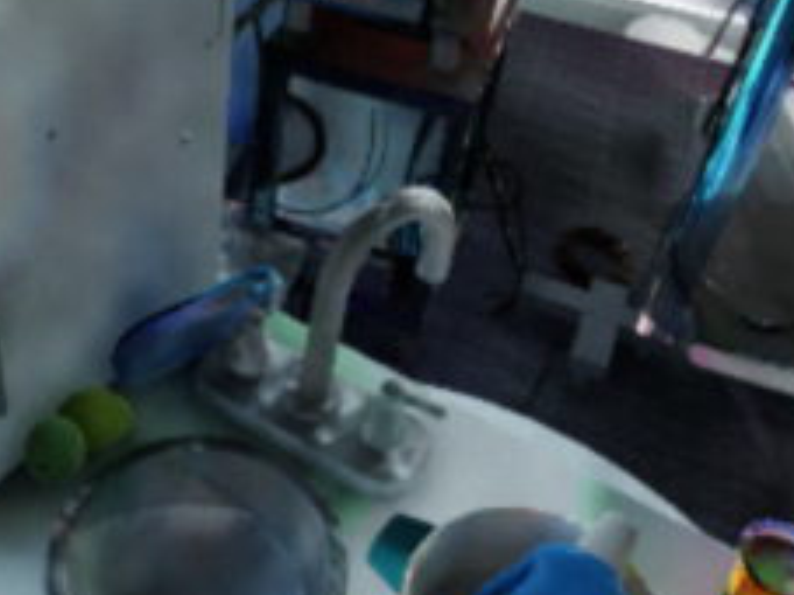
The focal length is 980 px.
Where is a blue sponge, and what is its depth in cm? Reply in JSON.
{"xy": [201, 323], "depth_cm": 60.8}
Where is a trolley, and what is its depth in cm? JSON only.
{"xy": [417, 78], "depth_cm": 188.8}
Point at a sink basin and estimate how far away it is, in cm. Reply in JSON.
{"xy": [243, 568], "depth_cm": 60.2}
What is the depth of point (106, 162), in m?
0.535
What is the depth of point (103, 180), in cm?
53.9
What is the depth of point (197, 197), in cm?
63.9
